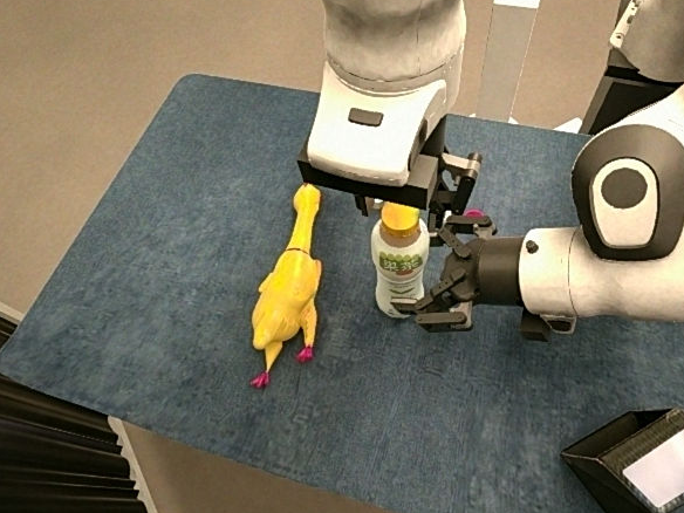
(1) Quick one: depth of the black box located at x=657, y=476 in cm?
Solution: roughly 43.6 cm
(2) 70 cm — is point x=561, y=313 closer than that to the camera? True or false?
Solution: true
(3) Which is further off, the yellow rubber chicken located at x=296, y=302 or point x=667, y=139?
Solution: the yellow rubber chicken located at x=296, y=302
(4) distance from camera to point x=387, y=281 in cm?
Solution: roughly 56.8 cm
(5) How far would I have to move to get from the yellow rubber chicken located at x=296, y=302 to the black box located at x=657, y=476 in a straight line in cm?
Solution: roughly 42.3 cm
